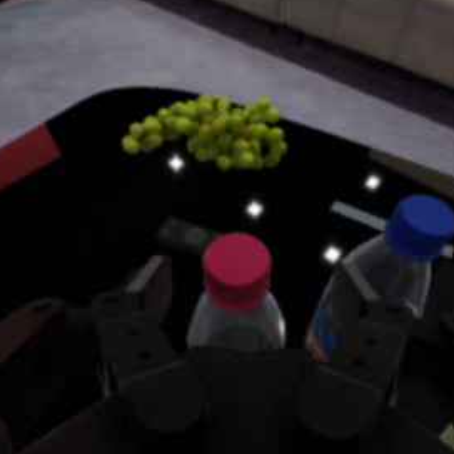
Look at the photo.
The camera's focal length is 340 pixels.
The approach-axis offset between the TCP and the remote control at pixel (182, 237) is 27 cm.
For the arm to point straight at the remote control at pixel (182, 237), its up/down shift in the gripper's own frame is 7 cm down.
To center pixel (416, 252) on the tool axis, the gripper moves 8 cm to the right and 0 cm up.
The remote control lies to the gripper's left.
